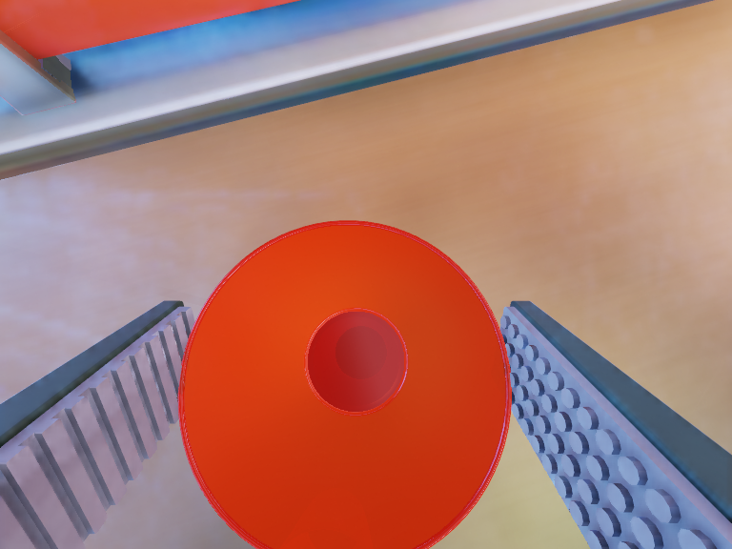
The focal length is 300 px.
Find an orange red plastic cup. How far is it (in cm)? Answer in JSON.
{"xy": [406, 409], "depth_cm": 12.3}
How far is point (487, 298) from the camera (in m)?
0.308
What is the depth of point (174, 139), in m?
0.353
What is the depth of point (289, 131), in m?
0.356
